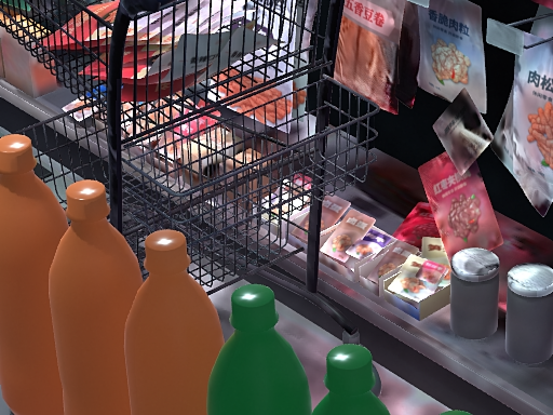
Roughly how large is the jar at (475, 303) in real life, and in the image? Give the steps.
Physical size ≈ 17.0 cm
Edges: (475, 247), (475, 340)
Size in pixels = 340 − 247 = 93 px
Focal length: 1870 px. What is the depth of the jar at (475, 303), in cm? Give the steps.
Depth = focal length × physical size ÷ size in pixels = 1870 × 17.0 ÷ 93 = 341.8 cm
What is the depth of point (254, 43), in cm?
310.6
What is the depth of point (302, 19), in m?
3.145
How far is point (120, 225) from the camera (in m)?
3.111
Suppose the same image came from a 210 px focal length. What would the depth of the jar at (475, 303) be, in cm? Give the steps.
Depth = focal length × physical size ÷ size in pixels = 210 × 17.0 ÷ 93 = 38.4 cm
